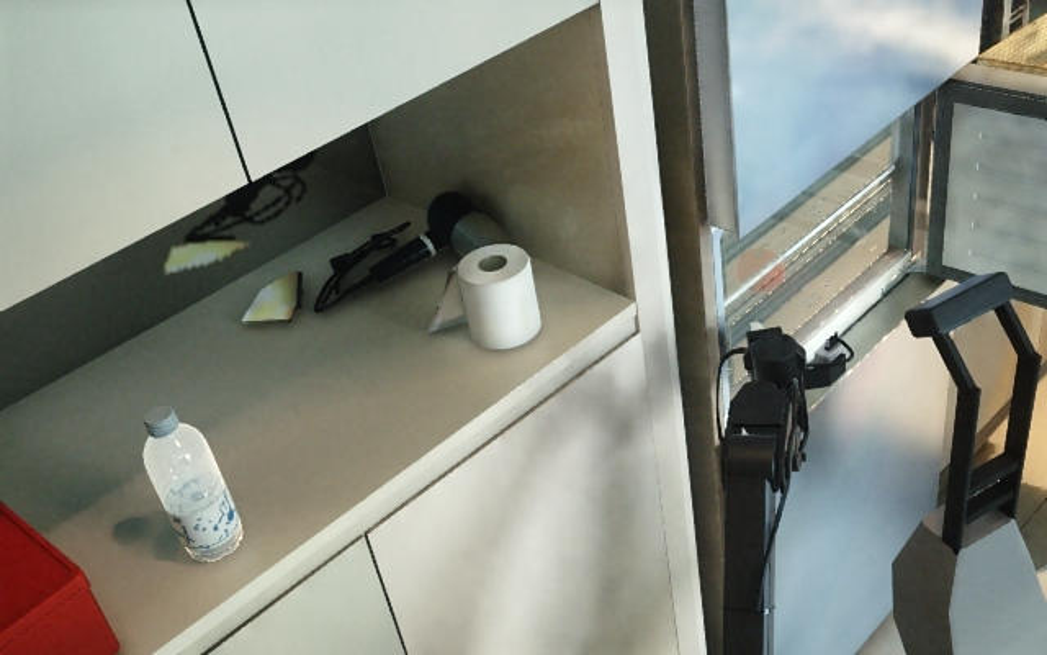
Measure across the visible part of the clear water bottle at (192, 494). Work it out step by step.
True span ≈ 6.4 cm
Endpoints: (164, 507), (223, 480)
Apparent span = √((223 - 164)² + (507 - 480)²) = 65 px
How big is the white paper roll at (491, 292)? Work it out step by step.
True span ≈ 13.1 cm
Endpoints: (479, 345), (503, 244)
Apparent span = √((503 - 479)² + (345 - 244)²) = 104 px
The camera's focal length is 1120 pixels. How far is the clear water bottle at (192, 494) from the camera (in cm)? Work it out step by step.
Depth = focal length · true span / apparent span = 1120 · 6.4 / 65 = 110.3 cm
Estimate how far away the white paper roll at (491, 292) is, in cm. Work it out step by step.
Depth = focal length · true span / apparent span = 1120 · 13.1 / 104 = 141.1 cm
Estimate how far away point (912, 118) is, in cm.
176.1
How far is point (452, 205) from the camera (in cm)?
156.6
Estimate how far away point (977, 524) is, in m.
1.215
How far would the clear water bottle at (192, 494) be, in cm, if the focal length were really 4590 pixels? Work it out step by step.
Depth = focal length · true span / apparent span = 4590 · 6.4 / 65 = 451.9 cm
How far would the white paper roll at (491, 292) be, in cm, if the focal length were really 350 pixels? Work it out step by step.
Depth = focal length · true span / apparent span = 350 · 13.1 / 104 = 44.1 cm
